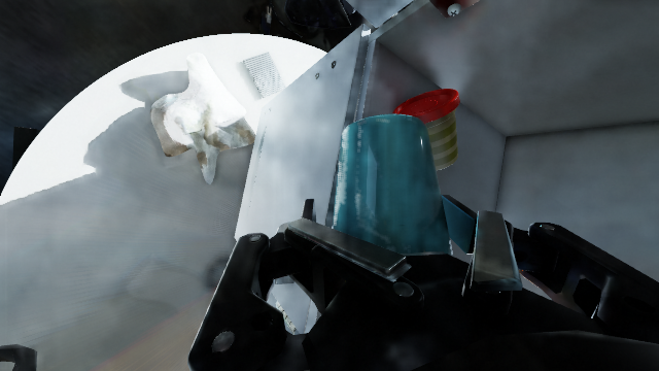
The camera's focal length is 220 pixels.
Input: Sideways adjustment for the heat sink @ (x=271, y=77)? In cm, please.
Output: That's 15.0 cm to the left.
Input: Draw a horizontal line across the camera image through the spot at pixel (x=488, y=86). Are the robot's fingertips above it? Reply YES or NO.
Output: NO.
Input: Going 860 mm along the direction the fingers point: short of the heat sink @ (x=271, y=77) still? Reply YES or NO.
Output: NO.
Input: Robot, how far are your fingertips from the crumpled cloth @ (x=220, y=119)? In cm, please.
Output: The gap is 34.3 cm.
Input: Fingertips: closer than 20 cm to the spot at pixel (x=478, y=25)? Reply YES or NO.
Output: YES.
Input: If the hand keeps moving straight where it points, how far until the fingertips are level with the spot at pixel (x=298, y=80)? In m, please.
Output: Looks like 0.161 m.
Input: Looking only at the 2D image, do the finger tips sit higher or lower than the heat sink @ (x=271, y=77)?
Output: In the 2D image, the finger tips appear lower than the heat sink @ (x=271, y=77).
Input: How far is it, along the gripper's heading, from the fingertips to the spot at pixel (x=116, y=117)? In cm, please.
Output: It's 23.9 cm.
